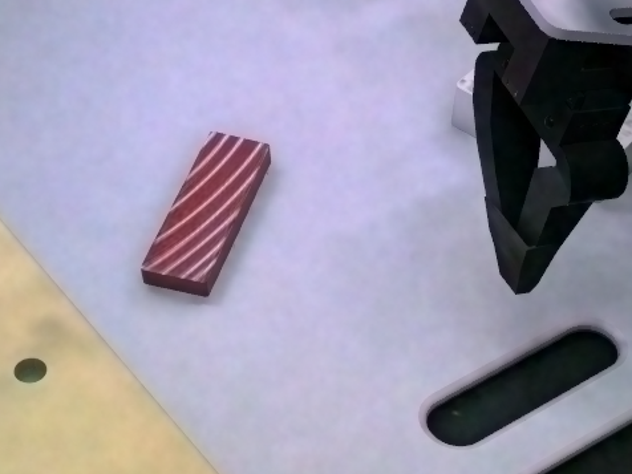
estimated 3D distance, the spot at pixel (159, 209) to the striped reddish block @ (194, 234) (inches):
1
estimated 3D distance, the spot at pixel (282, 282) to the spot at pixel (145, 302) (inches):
2
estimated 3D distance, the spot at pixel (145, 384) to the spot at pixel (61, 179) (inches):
4
